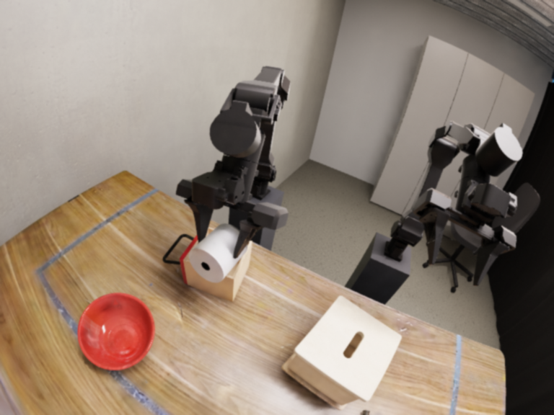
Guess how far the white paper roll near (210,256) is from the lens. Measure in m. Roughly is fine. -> 0.36 m
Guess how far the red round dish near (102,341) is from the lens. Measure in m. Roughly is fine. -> 0.35 m
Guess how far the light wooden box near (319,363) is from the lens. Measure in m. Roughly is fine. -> 0.32 m
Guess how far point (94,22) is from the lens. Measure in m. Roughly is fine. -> 0.44 m
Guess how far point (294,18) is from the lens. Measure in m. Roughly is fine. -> 1.40 m
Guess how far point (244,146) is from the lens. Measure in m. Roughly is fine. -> 0.28 m
